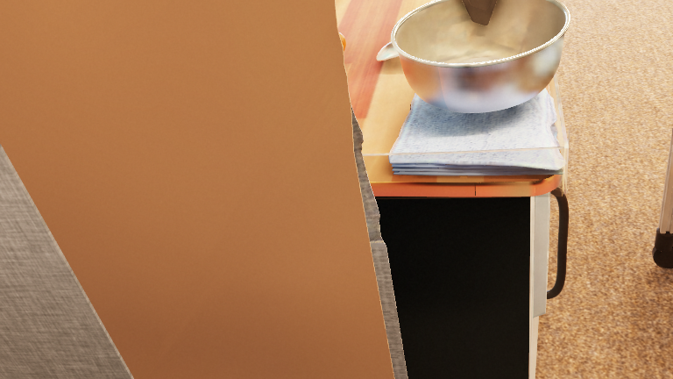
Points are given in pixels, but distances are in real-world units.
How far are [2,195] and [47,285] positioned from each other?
86 mm

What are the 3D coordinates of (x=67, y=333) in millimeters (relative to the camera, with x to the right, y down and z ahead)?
(-213, 114, 529)

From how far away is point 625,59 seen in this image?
1657mm

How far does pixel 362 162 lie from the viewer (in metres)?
0.38

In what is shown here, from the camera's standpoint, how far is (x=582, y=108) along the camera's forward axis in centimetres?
149.5

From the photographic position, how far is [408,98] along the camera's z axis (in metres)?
0.53

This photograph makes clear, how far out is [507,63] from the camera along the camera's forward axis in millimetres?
401

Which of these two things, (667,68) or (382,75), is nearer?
(382,75)

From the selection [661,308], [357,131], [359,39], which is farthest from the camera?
[661,308]

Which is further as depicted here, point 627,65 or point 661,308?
point 627,65

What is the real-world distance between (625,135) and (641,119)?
0.244ft

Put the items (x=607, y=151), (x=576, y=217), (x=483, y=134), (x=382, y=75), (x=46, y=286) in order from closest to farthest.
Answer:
1. (x=483, y=134)
2. (x=46, y=286)
3. (x=382, y=75)
4. (x=576, y=217)
5. (x=607, y=151)

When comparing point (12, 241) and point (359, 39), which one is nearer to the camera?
point (12, 241)

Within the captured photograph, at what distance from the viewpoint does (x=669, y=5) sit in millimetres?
1882

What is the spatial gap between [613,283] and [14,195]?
0.90 metres

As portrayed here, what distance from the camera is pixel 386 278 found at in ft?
1.44

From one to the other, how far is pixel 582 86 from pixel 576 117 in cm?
15.2

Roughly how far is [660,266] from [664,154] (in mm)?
344

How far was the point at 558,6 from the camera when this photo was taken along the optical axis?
44.5 centimetres

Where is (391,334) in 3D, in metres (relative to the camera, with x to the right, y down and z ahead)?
(0.039, 0.103, 0.475)

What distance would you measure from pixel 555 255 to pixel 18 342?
33.29 inches

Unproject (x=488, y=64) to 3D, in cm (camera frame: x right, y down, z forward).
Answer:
(9.1, -7.4, 39.8)

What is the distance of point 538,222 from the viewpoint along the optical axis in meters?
0.62
